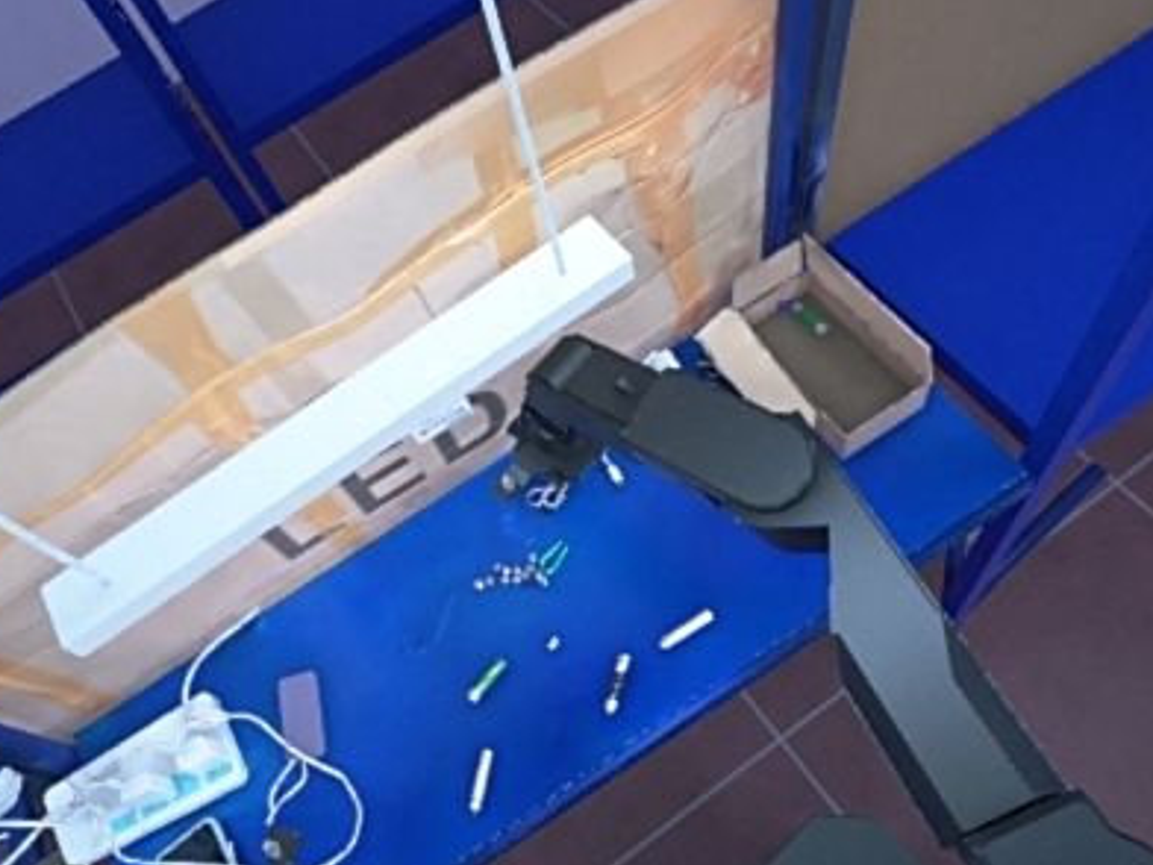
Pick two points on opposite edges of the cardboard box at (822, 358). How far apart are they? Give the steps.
Real span ≈ 25.0 cm
Edge pixels: (735, 278), (893, 423)
Span in the image = √((893 − 735)² + (423 − 278)²) = 214 px
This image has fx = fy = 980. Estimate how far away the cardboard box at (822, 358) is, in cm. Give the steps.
Distance = focal length × real span ÷ span in the image = 980 × 25.0 ÷ 214 = 114.5 cm
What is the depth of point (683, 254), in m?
1.177
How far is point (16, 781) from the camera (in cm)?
114.7
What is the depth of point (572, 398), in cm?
95.8
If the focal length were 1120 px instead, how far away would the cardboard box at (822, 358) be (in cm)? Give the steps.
Distance = focal length × real span ÷ span in the image = 1120 × 25.0 ÷ 214 = 130.8 cm
